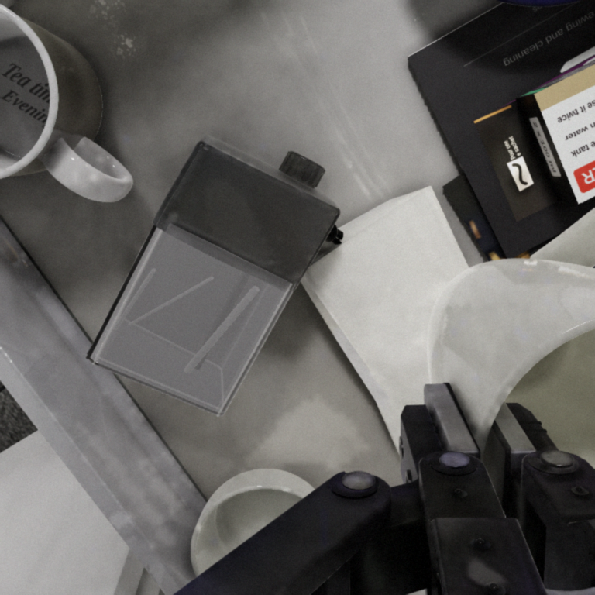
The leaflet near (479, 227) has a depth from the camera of 446 millimetres.
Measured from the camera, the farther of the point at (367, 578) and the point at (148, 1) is the point at (148, 1).
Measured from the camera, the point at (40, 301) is 443 millimetres away.
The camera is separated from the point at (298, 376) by 471 millimetres.
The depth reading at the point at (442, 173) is 443 millimetres.
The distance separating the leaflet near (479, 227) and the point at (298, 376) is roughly 160 millimetres.
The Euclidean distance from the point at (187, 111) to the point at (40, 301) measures 158 millimetres.
